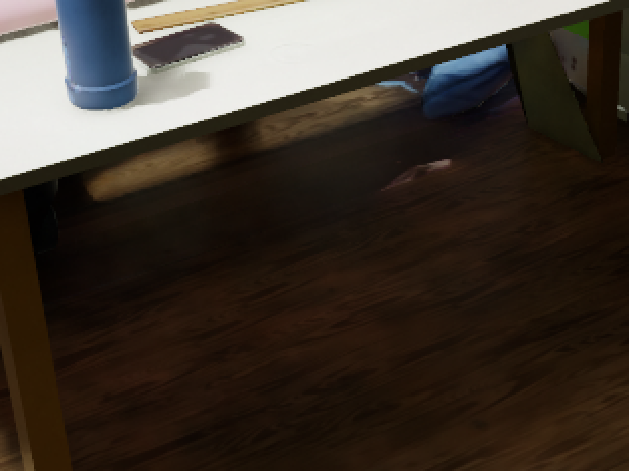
What's the range from the camera to the spot at pixel 210,121? Tell me briefly. Answer: I'd say 203 centimeters.
I need to know which of the spot at pixel 603,47 and the spot at pixel 128,49 is farther from the camera. Tell me briefly. Answer: That's the spot at pixel 603,47.
the depth at the blue flask at 85,81? Tell me briefly. Answer: It's 203 centimeters away.
Tell me the distance between the camera and the black phone at 190,43. Tell me briefly. Answer: It's roughly 221 centimeters from the lens.
